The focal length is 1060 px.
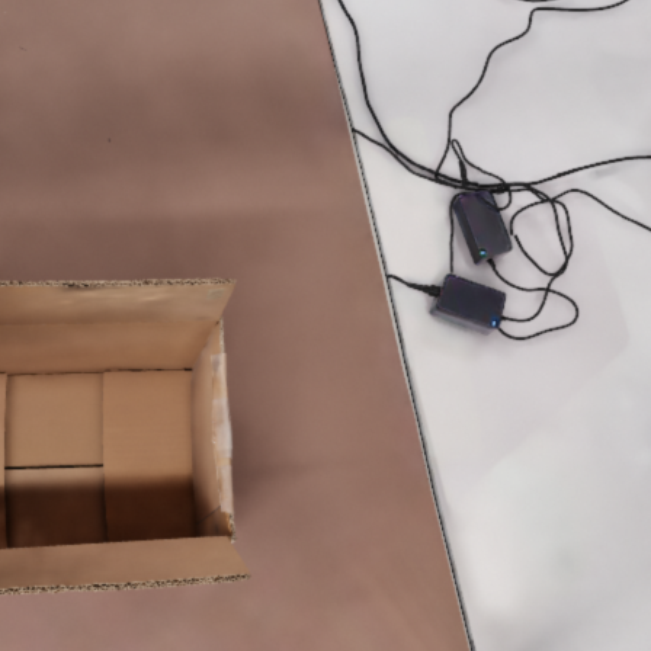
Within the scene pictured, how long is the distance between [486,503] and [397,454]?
0.12 meters

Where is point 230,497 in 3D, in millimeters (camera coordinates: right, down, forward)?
(-94, 171, 1043)

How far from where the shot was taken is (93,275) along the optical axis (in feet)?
4.21

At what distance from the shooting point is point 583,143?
1.50 metres

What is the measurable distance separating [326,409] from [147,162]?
1.247ft

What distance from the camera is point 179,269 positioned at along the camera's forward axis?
1310mm

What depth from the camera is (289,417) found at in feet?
4.23

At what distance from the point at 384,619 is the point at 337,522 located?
126mm

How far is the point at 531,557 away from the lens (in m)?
1.31

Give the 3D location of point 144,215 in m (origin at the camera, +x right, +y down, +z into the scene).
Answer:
(-0.224, -0.135, 1.320)

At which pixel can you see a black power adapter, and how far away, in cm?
(457,291), 136.0 cm

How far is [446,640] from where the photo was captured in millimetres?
1255

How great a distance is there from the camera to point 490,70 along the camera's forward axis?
1.50 metres

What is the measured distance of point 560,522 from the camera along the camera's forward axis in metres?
1.34
